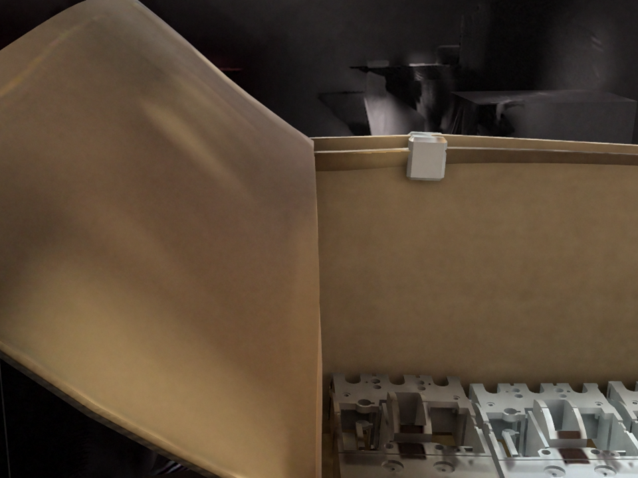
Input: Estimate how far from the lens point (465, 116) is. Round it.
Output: 130 cm
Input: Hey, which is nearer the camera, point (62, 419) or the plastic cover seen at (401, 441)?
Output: The plastic cover seen at (401, 441)
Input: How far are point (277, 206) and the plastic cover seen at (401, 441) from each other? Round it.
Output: 17 cm
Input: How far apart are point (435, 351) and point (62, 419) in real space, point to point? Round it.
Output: 70 cm
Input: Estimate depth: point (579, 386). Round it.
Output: 52 cm
